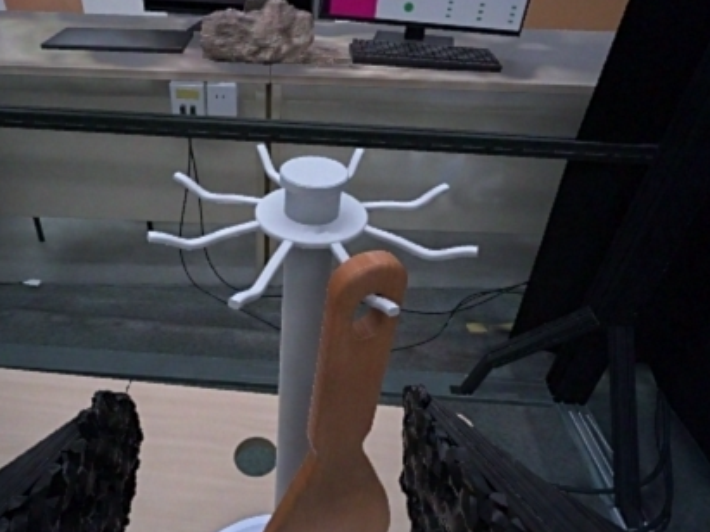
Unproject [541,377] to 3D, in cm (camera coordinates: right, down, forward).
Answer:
(51.4, 31.3, 157.2)

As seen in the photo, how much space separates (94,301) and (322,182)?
163.3 cm

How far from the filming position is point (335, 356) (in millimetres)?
172

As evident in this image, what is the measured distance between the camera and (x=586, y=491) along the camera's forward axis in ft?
4.15

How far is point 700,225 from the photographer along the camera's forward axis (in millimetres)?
1344

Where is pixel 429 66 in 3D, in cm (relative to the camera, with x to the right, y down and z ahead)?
(19.4, -54.1, 144.6)

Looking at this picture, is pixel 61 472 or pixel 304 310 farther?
pixel 304 310

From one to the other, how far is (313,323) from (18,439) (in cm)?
51.1

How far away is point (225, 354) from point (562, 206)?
946 millimetres

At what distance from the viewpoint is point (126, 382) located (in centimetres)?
61.9

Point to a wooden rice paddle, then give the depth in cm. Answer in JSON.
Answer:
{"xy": [341, 512], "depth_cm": 24.4}

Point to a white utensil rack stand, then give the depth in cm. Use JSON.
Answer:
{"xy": [301, 202], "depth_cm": 17.9}

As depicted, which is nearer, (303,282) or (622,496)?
(303,282)

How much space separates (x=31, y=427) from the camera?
0.55m

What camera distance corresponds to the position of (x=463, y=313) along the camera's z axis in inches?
69.03

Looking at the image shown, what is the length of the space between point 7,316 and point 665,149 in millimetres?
1742

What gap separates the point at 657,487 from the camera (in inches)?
52.68

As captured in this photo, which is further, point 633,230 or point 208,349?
point 208,349

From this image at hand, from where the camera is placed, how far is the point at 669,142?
1093 mm
